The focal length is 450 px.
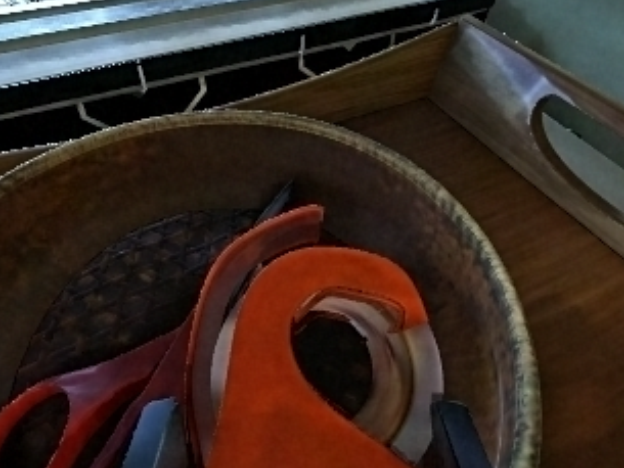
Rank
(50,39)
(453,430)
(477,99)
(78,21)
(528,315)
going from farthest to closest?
1. (78,21)
2. (50,39)
3. (477,99)
4. (528,315)
5. (453,430)

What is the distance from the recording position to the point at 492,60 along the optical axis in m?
0.326

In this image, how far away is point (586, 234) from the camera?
0.933 ft

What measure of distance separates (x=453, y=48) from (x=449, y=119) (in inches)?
2.25

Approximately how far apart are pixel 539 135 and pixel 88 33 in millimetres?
381

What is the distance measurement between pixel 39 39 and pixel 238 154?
246 mm

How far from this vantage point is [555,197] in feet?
0.985

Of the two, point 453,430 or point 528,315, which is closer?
point 453,430

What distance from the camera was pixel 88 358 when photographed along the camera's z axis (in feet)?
0.705

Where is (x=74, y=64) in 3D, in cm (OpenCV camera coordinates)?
(-19.7, -14.2, 35.6)

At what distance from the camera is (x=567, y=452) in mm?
205

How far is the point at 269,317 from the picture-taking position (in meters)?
0.100

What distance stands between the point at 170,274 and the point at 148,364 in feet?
0.206

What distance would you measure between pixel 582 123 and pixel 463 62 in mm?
208

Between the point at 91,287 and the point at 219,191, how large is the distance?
0.292 feet

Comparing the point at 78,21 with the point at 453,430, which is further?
the point at 78,21

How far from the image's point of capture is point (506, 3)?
1.619ft

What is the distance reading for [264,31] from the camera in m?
0.407

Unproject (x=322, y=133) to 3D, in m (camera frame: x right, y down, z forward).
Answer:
(0.005, -0.058, 0.251)

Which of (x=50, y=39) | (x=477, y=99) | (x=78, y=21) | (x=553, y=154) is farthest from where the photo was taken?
(x=78, y=21)

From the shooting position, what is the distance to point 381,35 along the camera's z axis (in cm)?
46.6

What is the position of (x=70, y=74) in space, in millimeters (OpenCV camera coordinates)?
(-193, -129, 345)

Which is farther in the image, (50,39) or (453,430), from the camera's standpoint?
(50,39)
